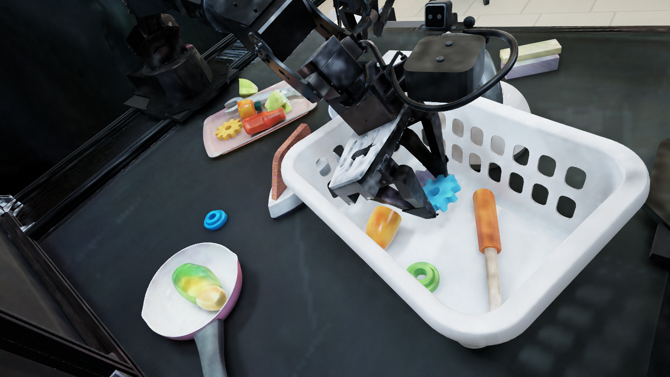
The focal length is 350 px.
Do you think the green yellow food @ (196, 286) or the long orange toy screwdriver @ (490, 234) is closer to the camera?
The long orange toy screwdriver

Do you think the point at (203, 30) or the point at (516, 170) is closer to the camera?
The point at (516, 170)

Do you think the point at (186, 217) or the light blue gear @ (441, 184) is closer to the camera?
The light blue gear @ (441, 184)

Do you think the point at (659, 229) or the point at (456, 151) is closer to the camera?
The point at (659, 229)

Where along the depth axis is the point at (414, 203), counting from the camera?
32.2 cm

